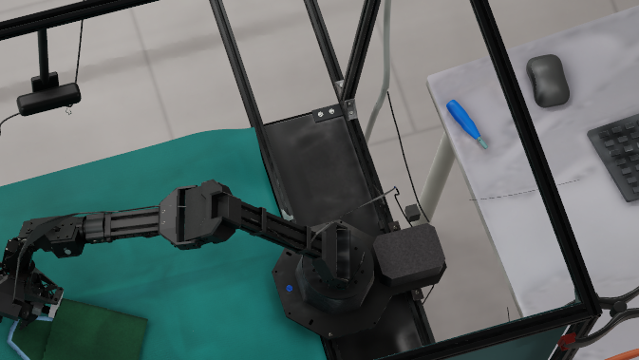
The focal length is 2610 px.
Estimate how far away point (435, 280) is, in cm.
456.6
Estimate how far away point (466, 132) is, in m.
4.719
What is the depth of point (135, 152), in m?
4.663
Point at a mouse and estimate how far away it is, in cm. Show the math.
Position in the image: (542, 85)
Edge pixels: (540, 56), (555, 106)
Apparent size = √((555 − 540)² + (106 − 56)²) = 52 px
Real size ≈ 9.5 cm
Depth = focal length × real size ÷ apparent size = 2610 × 9.5 ÷ 52 = 476.8 cm
